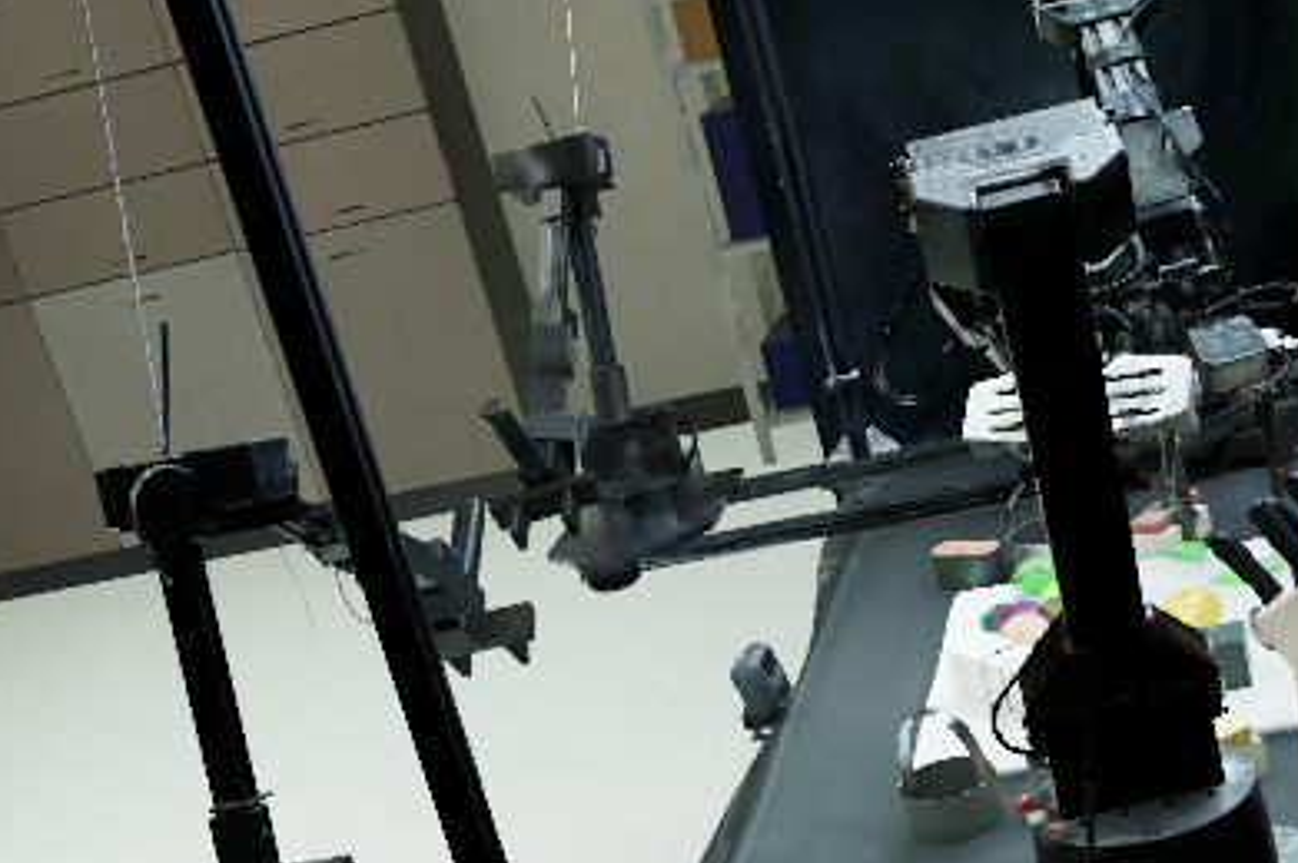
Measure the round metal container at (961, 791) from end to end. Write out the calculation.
Actual span ≈ 9.0 cm
Edge pixels: (928, 707), (962, 842)
Span in pixels = √((962 − 928)² + (842 − 707)²) = 139 px
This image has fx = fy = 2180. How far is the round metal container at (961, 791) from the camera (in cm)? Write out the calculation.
Distance from the camera = focal length × actual span ÷ span in pixels = 2180 × 9.0 ÷ 139 = 141.2 cm
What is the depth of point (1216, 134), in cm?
213.1
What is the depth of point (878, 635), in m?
1.796
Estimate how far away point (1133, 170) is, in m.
1.644
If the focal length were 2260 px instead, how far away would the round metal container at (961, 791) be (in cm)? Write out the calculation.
Distance from the camera = focal length × actual span ÷ span in pixels = 2260 × 9.0 ÷ 139 = 146.3 cm
